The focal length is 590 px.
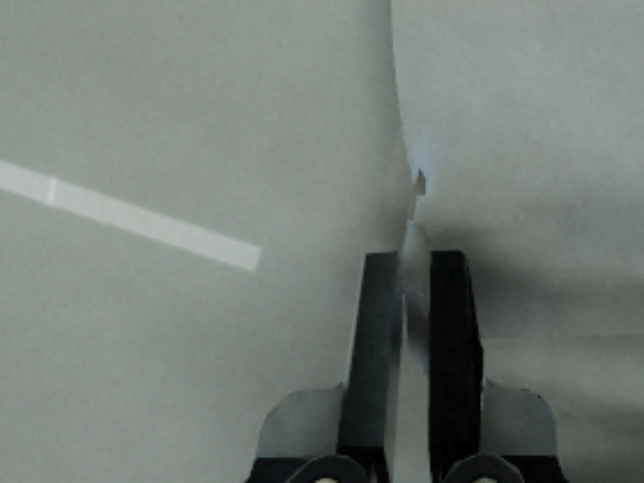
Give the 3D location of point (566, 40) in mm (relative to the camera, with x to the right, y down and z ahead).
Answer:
(44, -36, 97)

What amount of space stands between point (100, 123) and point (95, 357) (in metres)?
0.063

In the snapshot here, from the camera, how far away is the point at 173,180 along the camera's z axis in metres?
0.135

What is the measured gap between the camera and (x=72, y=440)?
181 millimetres

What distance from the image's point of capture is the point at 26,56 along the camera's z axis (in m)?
0.127

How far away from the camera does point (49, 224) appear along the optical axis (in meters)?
0.147

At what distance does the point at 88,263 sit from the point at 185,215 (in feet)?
0.090

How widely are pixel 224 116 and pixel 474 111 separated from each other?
2.02 inches

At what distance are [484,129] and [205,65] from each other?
56 mm

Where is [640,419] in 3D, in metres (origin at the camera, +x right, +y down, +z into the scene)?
(0.082, 0.046, 0.141)

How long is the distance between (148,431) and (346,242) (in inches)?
3.19

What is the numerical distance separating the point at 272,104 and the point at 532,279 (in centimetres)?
6.5

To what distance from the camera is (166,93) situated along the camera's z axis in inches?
4.94

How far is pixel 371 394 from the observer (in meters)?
0.091

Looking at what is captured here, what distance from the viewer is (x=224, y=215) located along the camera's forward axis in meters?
0.137

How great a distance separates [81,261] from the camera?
0.493 feet

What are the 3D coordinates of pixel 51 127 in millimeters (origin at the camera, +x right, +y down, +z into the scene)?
(-53, -24, 134)

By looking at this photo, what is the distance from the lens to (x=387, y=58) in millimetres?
113
